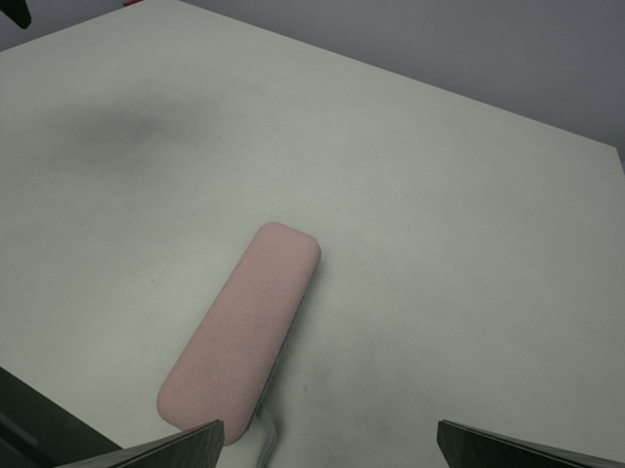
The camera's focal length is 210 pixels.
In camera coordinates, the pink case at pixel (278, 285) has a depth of 183 mm.
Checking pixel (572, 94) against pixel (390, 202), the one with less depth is pixel (390, 202).
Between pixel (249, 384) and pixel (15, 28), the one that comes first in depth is pixel (249, 384).
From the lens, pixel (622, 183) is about 376 mm away.
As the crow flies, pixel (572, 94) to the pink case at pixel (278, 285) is 648 mm.
